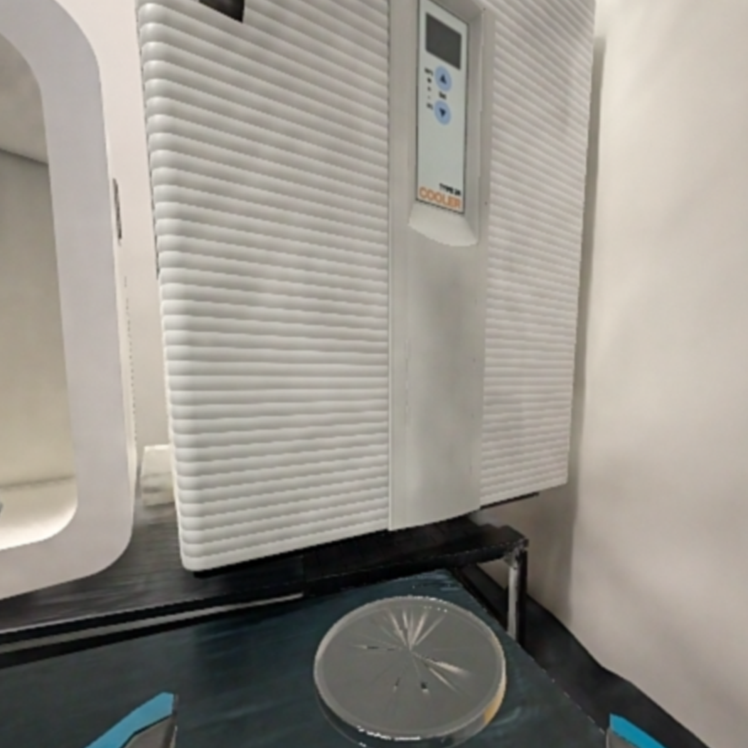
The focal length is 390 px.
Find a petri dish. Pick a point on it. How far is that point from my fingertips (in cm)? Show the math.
Where the fingertips would meet: pixel (399, 725), depth ≈ 11.8 cm
Petri dish: pixel (430, 664), depth ≈ 19.2 cm
Forward = object depth − fingertip depth = 19.2 − 11.8 = 7.4 cm
Right of the fingertips ≈ 1.2 cm
Down from the fingertips ≈ 2.7 cm
Straight-line distance = √(forward² + right² + down²) = √(7.4² + 1.2² + 2.7²) = 8.0 cm
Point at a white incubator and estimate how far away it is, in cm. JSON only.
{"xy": [408, 170], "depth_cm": 24.5}
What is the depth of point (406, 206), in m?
0.248
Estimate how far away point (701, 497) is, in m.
0.286
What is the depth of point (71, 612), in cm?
24.7
